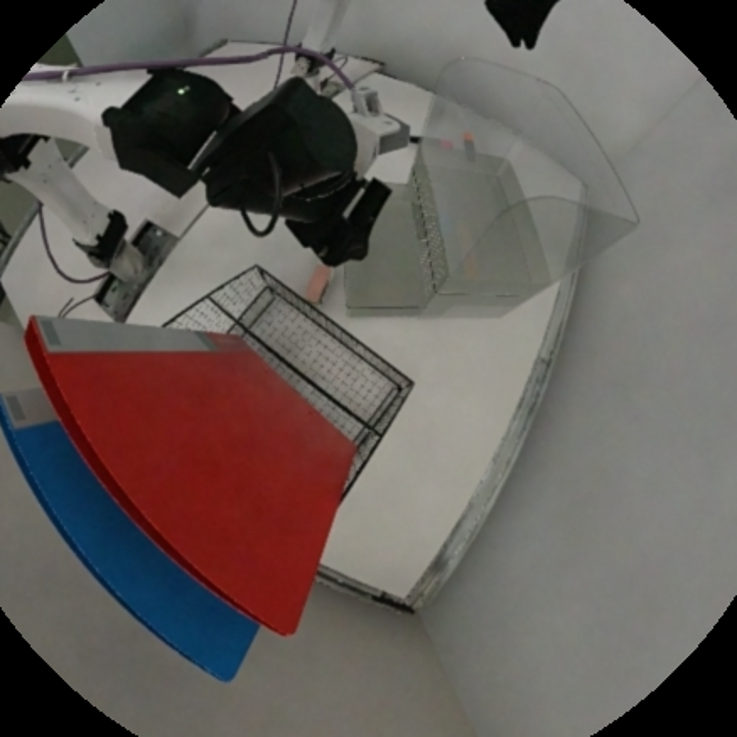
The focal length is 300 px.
> is the clear container near (464,201) more distant from the lens than the point at (258,516)
Reply YES or NO.
YES
> is the red folder near (208,451) more distant from the lens than the point at (43,299)
Reply YES or NO.
NO
> is the point at (430,486) more distant from the lens than the point at (235,462)
Reply YES or NO.
YES
> is the point at (242,619) more distant from the lens than the point at (169,523)
Reply YES or NO.
YES
> From where this photo was taken, how far away is the point at (459,375) (centimeters)?
~48.6 centimetres
> How far is the point at (242,619) located from the red folder near (208,451) (centimeters)?
~11.7 centimetres
